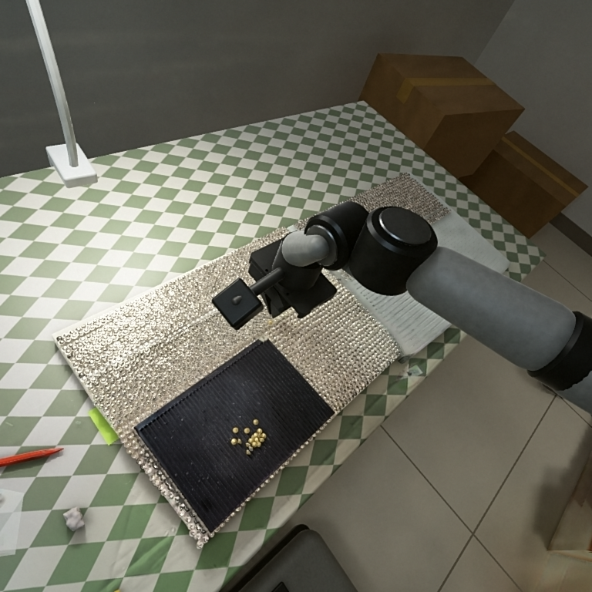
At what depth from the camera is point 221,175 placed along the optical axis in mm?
736

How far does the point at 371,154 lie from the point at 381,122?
17.4 cm

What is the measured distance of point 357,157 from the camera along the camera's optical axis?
91.1 centimetres

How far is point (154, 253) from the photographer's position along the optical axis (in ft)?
1.931

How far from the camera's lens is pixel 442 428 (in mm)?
1388

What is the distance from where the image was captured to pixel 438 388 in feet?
4.865

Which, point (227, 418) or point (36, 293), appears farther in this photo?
point (36, 293)

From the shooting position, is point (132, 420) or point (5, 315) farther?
point (5, 315)

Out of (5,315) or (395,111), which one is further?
(395,111)

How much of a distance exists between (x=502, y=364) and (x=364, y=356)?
53.85 inches

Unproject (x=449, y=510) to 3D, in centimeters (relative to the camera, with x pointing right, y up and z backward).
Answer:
(50.3, -70.2, -122.5)

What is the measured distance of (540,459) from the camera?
1434mm

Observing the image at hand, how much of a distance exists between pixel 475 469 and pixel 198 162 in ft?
4.425

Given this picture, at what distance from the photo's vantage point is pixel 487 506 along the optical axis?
1270 millimetres

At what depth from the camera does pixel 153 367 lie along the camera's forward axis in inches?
18.51

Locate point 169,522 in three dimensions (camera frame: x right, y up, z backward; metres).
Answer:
(-0.136, -0.243, -0.403)

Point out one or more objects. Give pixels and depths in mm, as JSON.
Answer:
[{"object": "red-orange stick", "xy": [28, 456], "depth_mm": 393}, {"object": "black grooved tray", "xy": [196, 413], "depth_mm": 444}]

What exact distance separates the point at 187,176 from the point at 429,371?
55.6 cm
